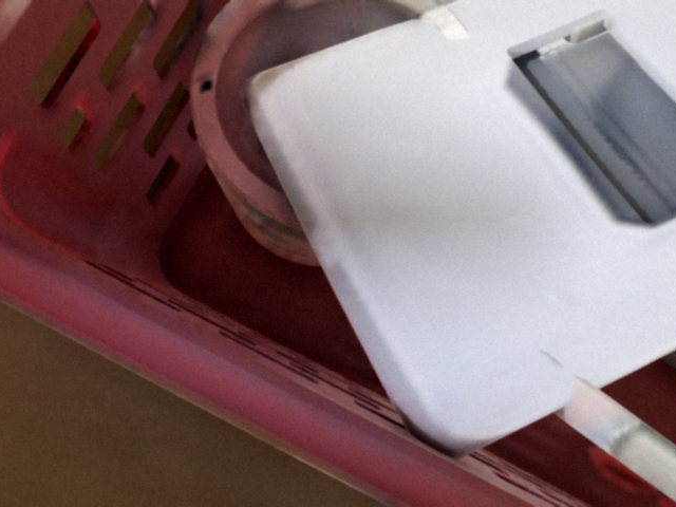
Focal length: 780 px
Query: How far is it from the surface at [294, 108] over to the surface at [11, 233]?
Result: 5.6 cm
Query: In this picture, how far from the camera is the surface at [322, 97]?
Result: 14.1 cm
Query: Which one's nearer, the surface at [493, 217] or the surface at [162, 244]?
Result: the surface at [493, 217]
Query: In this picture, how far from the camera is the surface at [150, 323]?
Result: 10.1 cm
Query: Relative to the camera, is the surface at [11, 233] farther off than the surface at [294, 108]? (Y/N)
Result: N
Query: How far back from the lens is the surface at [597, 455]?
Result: 18.9 cm
